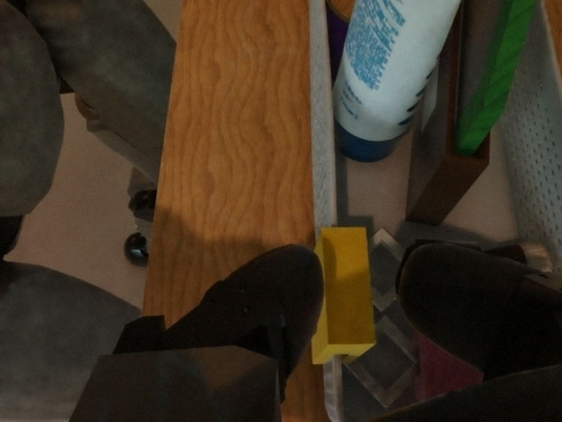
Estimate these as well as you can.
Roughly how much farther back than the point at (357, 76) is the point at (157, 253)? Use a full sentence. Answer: The extra depth of the point at (157, 253) over the point at (357, 76) is 4.1 cm.
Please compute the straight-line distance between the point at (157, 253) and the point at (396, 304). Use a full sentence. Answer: The 3D distance between the point at (157, 253) and the point at (396, 304) comes to 10.9 cm.
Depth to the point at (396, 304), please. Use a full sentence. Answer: The distance between the camera and the point at (396, 304) comes out to 24.6 cm.
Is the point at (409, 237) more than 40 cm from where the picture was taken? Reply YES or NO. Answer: NO
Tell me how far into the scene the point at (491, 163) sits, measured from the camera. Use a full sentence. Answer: From where the picture was taken, the point at (491, 163) is about 27.2 cm away.
